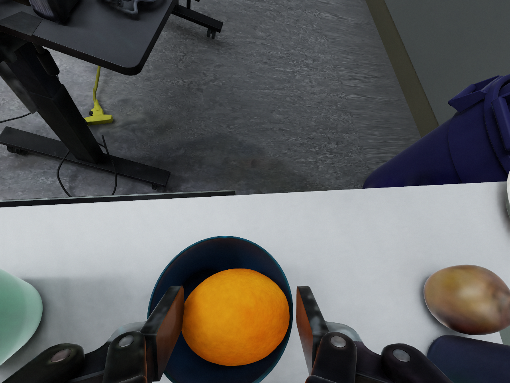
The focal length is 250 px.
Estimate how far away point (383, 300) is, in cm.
25.4
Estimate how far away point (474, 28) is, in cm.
139.0
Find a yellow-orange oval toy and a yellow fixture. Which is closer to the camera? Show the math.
Yellow-orange oval toy: pixel (214, 316), depth ≈ 12.1 cm
Yellow fixture: pixel (101, 118), depth ≈ 110.7 cm
Compare the depths: 12.1 < 110.7
Closer: yellow-orange oval toy
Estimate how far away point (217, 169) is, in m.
1.211
